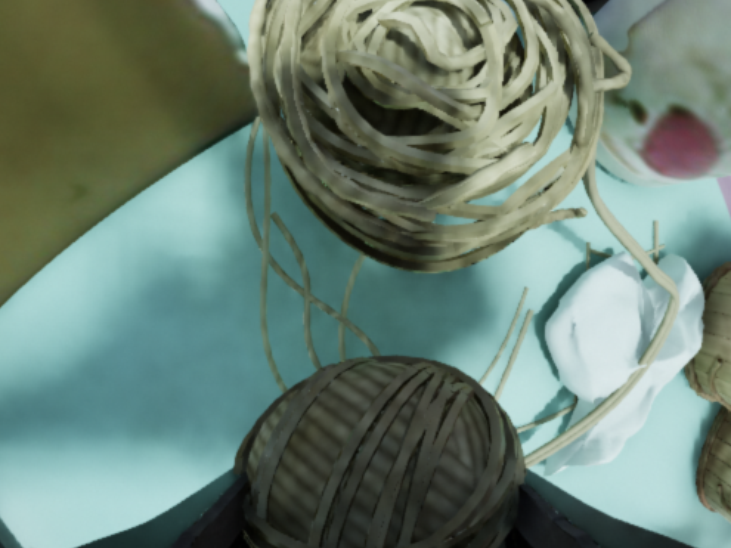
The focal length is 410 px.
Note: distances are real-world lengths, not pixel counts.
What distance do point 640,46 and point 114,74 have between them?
157mm

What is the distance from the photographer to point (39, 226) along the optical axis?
0.137 metres

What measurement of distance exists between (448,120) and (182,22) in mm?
80

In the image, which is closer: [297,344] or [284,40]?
[284,40]

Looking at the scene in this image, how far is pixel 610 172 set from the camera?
154 mm

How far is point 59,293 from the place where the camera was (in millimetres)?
167

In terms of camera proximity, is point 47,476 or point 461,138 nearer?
point 461,138

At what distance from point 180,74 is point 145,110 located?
18 mm

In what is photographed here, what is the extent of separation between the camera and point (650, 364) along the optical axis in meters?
0.132

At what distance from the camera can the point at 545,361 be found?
16.4 cm

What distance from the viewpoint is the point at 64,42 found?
7.5 cm

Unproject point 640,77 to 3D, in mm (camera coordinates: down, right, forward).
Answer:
(-60, 85, 98)

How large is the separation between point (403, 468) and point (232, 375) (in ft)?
0.399

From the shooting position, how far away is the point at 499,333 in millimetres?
164

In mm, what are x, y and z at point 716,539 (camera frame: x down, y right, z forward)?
(193, 246, 174)

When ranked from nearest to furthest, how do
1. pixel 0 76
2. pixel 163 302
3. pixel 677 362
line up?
1. pixel 0 76
2. pixel 677 362
3. pixel 163 302

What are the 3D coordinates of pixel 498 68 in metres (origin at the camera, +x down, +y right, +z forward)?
(-0.042, 0.027, 0.074)

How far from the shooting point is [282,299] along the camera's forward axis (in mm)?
164

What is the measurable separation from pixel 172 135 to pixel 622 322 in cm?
18.7

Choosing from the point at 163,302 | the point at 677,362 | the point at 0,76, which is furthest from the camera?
the point at 163,302

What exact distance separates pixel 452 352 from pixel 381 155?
0.347 ft

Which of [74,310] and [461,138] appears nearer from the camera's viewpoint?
[461,138]

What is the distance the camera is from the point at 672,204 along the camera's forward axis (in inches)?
6.18
